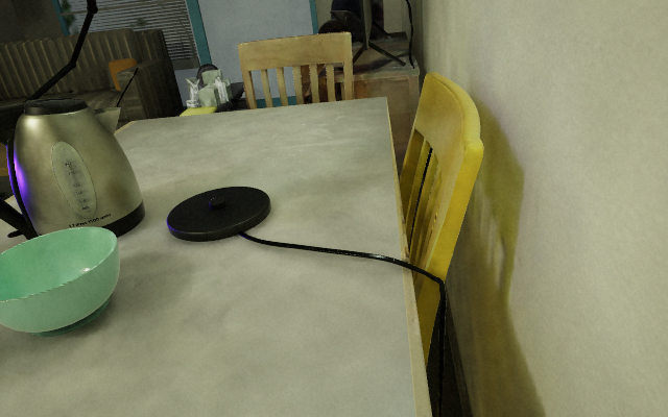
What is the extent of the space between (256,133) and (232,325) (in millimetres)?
698

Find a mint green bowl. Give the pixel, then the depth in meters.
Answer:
[70, 268], 0.584 meters

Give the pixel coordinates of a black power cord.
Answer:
(339,250)

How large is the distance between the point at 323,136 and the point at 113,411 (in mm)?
739

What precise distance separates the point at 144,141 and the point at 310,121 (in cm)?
42.2

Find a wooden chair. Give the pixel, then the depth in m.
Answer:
[452,112], 0.676 m

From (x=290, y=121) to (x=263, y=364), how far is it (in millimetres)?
831

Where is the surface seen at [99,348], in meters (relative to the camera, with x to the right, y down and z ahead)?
(-0.243, 0.145, 0.480)

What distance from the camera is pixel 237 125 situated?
3.936 ft

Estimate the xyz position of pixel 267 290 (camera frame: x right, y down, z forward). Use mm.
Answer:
(-77, 95, 538)

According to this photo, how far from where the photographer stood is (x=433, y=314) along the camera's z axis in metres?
0.590

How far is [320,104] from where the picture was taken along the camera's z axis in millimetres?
1297

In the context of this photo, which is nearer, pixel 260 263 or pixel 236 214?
pixel 260 263

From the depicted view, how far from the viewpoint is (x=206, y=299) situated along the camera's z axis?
1.755ft

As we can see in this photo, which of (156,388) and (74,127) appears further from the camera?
(74,127)

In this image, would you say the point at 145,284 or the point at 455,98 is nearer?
the point at 145,284

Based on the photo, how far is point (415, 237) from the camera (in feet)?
2.732

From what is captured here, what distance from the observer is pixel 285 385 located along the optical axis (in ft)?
1.339

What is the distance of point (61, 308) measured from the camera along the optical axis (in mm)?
471

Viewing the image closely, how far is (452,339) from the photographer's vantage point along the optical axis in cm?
137.4
